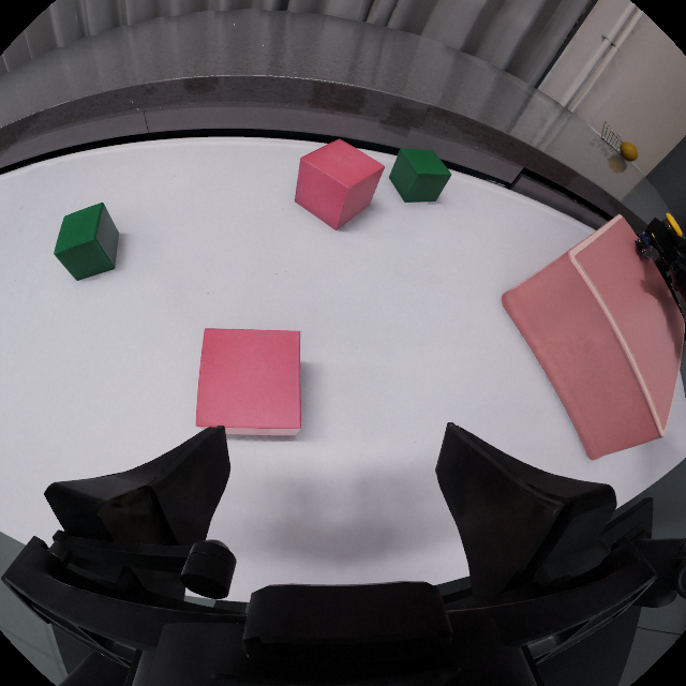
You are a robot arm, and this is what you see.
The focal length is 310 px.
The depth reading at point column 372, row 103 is 29.1 cm.
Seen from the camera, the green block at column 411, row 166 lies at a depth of 29.9 cm.
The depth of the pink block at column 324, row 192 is 26.5 cm.
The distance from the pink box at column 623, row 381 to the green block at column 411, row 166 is 31.6 cm.
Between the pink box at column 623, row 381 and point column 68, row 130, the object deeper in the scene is point column 68, row 130.
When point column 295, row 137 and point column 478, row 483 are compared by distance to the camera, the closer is point column 478, row 483.
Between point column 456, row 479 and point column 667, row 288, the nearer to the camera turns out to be point column 456, row 479.
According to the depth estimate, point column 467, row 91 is 35.5 cm from the camera.
